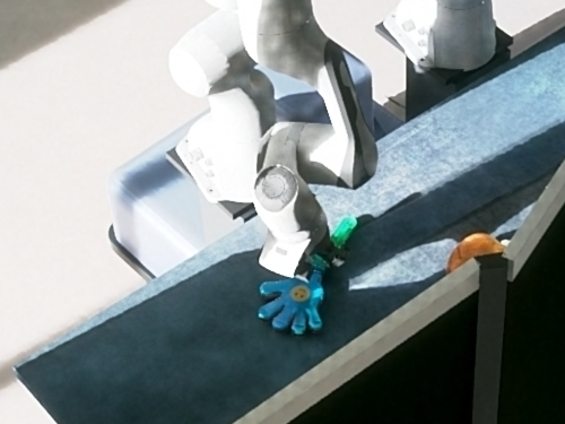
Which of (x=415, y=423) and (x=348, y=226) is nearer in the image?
(x=415, y=423)

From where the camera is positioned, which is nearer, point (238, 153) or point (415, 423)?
point (415, 423)

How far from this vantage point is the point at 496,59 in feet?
10.520

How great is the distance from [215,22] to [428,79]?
0.635m

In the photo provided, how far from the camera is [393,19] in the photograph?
326.8 centimetres

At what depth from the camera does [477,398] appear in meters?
1.664

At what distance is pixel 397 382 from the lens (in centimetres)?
155.0

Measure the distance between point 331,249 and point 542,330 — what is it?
106.1cm

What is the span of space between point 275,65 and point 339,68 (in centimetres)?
9.8

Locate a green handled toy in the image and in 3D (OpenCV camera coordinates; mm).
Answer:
(292, 293), at (16, 137, 2832)

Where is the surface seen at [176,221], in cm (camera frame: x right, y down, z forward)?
(-21.6, 1.8, 342.9)

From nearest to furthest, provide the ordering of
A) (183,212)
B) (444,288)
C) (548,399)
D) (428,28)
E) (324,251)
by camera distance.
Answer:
1. (444,288)
2. (548,399)
3. (324,251)
4. (428,28)
5. (183,212)

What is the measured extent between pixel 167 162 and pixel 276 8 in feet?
3.722

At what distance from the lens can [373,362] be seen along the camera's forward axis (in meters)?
1.496

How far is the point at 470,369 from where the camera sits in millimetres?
1634

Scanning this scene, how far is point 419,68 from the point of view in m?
3.189

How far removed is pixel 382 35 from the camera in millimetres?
3259

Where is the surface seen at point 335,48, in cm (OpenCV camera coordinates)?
(7.8, -24.4, 252.5)
